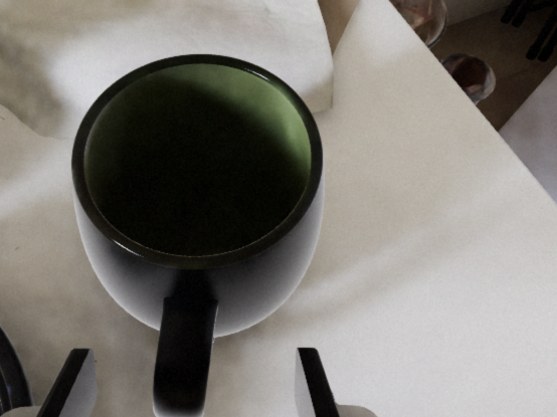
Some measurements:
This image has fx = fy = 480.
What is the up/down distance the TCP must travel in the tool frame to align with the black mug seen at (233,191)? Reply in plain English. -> Roughly 1.3 in up.
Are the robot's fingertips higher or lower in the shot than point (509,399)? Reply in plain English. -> In the shot, the robot's fingertips appear higher than point (509,399).
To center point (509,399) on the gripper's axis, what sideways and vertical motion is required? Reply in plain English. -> Move 6.0 in right and 2.2 in down.
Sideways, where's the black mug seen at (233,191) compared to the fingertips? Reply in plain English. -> About 0.6 in right.
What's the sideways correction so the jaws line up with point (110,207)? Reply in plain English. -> 1.8 in left or so.
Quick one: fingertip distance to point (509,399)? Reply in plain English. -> I estimate 6.6 in.
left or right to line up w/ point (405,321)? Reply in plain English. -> Right, I think.
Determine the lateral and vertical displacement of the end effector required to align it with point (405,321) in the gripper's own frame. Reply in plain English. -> Move the gripper 4.2 in right and 1.1 in down.
